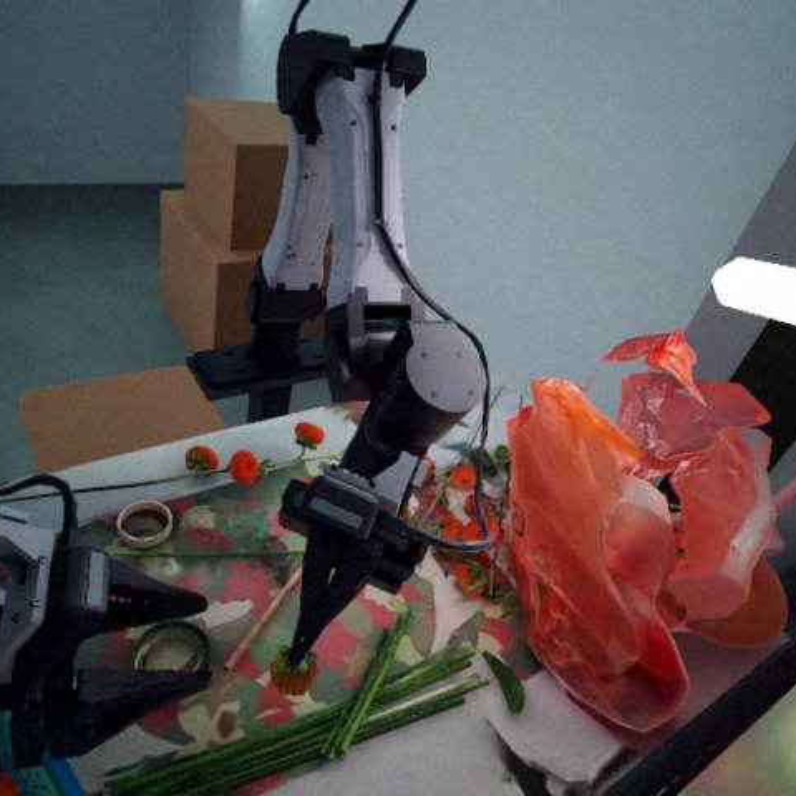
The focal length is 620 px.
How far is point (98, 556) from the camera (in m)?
0.32
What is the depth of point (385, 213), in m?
0.48
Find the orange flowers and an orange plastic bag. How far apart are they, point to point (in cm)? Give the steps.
Orange flowers: at (453, 533), depth ≈ 62.3 cm
Orange plastic bag: at (599, 601), depth ≈ 51.4 cm
Offset in the image plane ≈ 11.3 cm
Depth offset = 62.3 − 51.4 = 10.9 cm
Straight-line distance = √(offset in the image plane² + depth offset²) = √(11.3² + 10.9²) = 15.7 cm
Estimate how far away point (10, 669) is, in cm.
31.7
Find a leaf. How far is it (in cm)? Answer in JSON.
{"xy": [516, 689], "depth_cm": 53.8}
